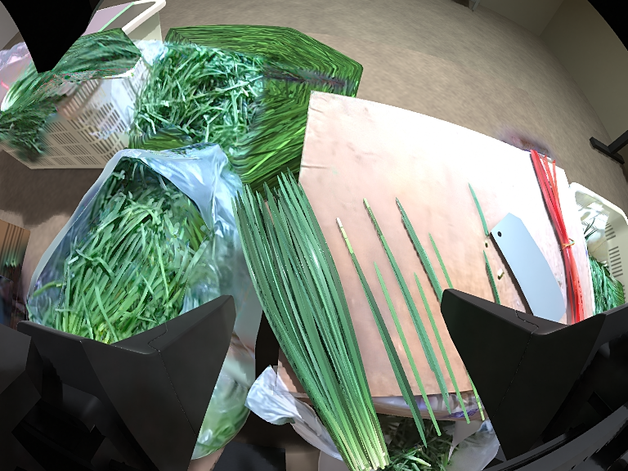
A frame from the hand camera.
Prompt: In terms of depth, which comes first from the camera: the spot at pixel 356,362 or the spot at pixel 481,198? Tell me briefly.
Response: The spot at pixel 356,362 sits closer.

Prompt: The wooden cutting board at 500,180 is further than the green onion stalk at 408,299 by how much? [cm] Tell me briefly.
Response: Looks like 9.1 centimetres.

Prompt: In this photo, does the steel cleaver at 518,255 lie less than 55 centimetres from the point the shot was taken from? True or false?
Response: True.

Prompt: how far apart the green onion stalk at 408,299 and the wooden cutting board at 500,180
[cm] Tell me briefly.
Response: Roughly 28.7 centimetres in a straight line.

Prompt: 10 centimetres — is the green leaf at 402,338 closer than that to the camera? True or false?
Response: False.

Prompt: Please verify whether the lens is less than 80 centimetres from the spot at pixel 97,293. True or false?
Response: True.

